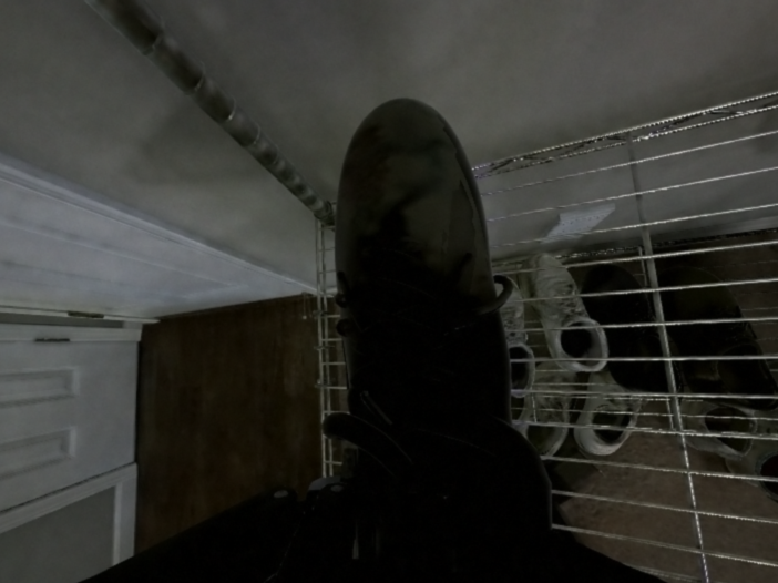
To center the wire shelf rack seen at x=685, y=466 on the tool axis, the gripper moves 27 centimetres to the right and 3 centimetres down.
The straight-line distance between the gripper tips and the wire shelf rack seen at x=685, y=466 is 28 centimetres.
